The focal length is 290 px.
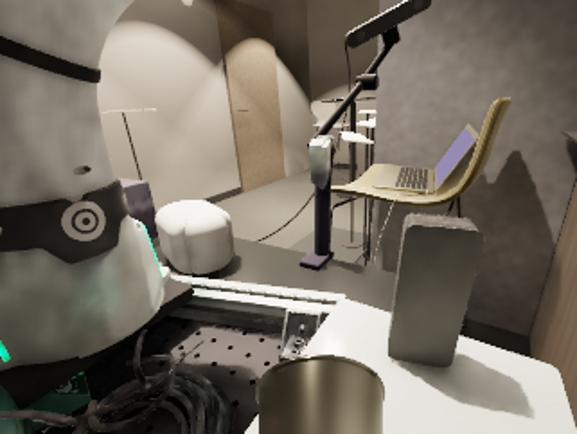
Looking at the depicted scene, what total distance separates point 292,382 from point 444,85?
1.30 meters

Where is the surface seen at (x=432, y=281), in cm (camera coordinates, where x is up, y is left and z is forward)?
(-4.9, -11.0, 20.9)

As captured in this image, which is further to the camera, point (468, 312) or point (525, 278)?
point (468, 312)

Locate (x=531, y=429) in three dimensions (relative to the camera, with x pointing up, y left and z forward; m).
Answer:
(-0.147, -0.170, 0.183)

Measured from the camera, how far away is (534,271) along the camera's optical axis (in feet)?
3.65

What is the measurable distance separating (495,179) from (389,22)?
852 mm

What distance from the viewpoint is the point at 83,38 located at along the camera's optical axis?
0.24 meters

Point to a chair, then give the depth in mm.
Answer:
(486,137), 716 mm

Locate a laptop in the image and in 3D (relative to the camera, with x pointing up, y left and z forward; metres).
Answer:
[396,173], at (0.167, -0.444, 1.137)

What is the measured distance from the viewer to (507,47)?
0.97 metres

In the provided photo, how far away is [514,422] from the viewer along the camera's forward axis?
0.19 m

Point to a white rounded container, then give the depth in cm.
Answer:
(204, 249), 48.4 cm

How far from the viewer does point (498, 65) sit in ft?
3.27

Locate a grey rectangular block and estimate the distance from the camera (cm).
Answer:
(425, 247), 20.2 cm

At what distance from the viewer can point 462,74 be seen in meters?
1.07

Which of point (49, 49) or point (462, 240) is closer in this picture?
point (462, 240)

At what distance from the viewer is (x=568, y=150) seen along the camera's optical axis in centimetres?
94.4

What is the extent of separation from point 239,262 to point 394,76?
1.09 metres

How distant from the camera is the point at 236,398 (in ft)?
0.90

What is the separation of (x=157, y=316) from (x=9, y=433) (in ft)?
0.43

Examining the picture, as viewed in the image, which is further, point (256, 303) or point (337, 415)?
point (256, 303)
